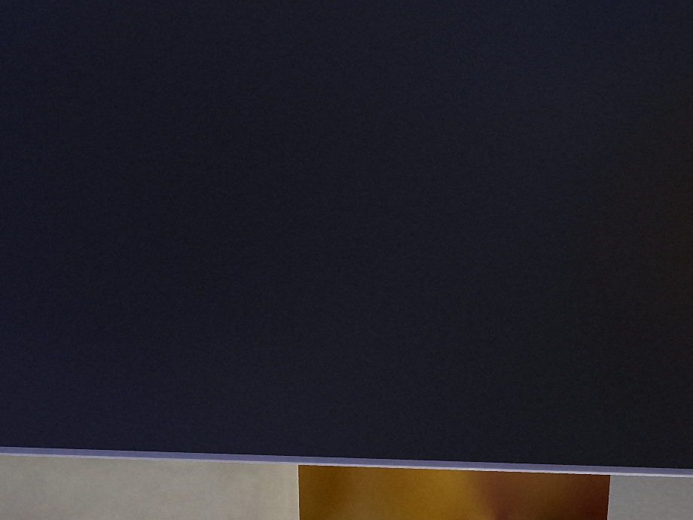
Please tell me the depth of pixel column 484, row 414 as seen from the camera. roughly 91.2 cm
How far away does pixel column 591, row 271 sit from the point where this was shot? roughly 92.5 cm
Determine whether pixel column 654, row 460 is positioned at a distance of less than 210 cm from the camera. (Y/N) Y
